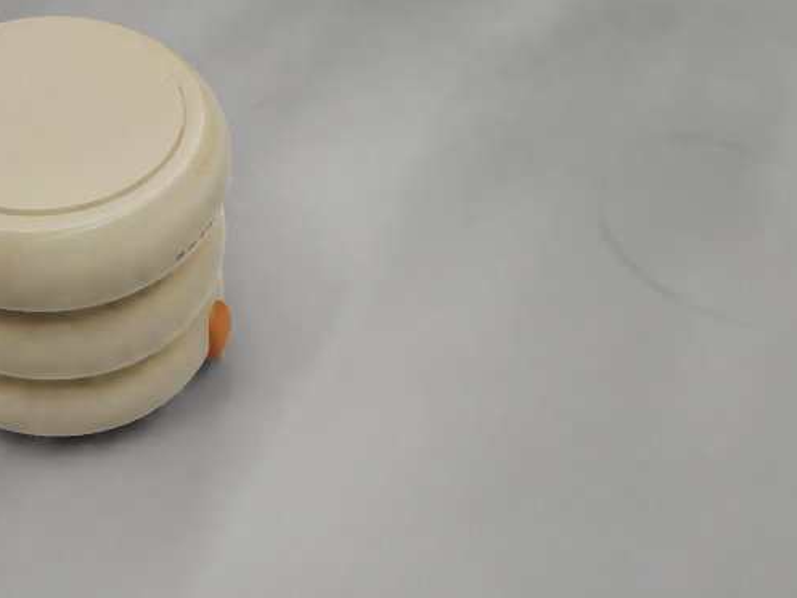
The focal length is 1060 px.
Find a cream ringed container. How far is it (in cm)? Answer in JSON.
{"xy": [65, 238], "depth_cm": 26.6}
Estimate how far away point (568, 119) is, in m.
0.451
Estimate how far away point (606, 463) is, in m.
0.340
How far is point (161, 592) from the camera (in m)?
0.304
